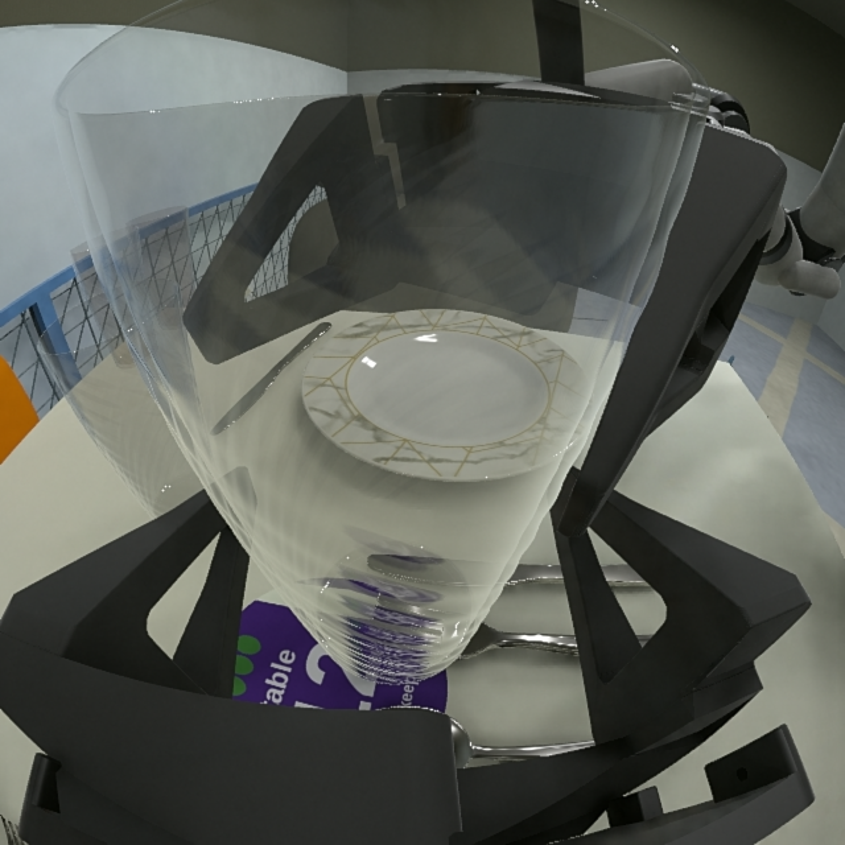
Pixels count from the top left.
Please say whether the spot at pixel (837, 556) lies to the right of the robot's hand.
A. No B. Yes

B. Yes

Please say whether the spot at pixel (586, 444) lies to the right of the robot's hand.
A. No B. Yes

B. Yes

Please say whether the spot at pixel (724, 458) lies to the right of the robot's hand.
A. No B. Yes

B. Yes

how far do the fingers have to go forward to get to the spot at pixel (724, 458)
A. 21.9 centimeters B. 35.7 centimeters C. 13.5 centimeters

C. 13.5 centimeters

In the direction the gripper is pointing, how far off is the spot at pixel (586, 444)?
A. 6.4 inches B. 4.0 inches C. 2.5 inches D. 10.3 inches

A. 6.4 inches

